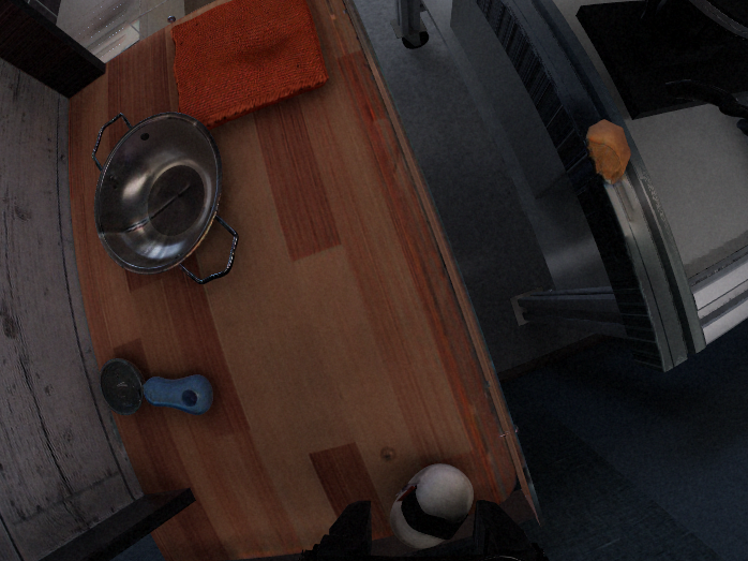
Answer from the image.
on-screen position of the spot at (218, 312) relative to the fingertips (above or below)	Above.
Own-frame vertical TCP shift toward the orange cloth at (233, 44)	Up.
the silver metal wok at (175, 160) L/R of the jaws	Left.
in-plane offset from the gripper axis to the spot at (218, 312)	122 mm to the left, then 103 mm up.
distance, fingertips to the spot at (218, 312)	165 mm.
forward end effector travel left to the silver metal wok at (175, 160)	38 mm.
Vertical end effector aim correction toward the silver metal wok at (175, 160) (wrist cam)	Up.
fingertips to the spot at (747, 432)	275 mm.
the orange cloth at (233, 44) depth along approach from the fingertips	28 mm.
